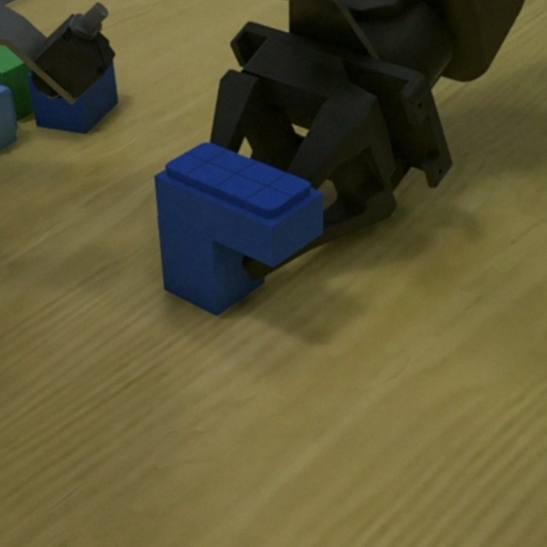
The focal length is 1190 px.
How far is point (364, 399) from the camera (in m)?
0.458
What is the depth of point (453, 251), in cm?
53.5
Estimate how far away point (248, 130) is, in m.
0.546
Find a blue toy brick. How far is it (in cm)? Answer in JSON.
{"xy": [223, 184], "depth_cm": 47.6}
